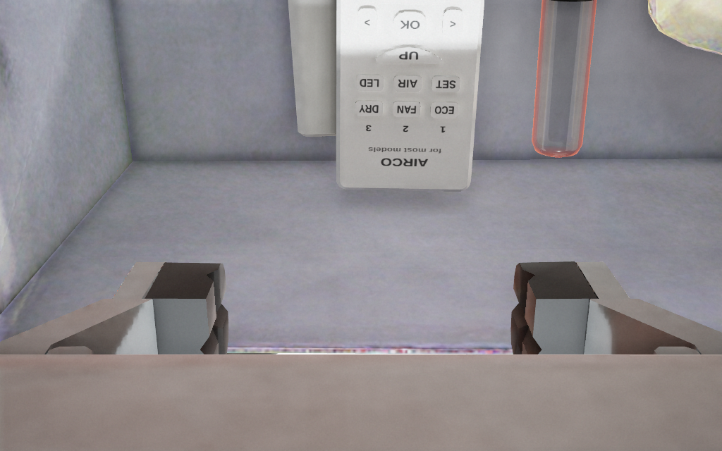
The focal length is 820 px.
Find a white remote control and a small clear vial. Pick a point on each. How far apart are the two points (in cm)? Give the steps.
White remote control: pixel (429, 74), depth ≈ 24.7 cm
Small clear vial: pixel (557, 36), depth ≈ 26.9 cm
Offset across the image ≈ 4.7 cm
Depth offset = 26.9 - 24.7 = 2.2 cm
Distance = √(offset across the image² + depth offset²) = √(4.7² + 2.2²) = 5.2 cm
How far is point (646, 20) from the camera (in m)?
0.286
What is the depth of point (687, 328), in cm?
11.4
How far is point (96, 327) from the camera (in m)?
0.116
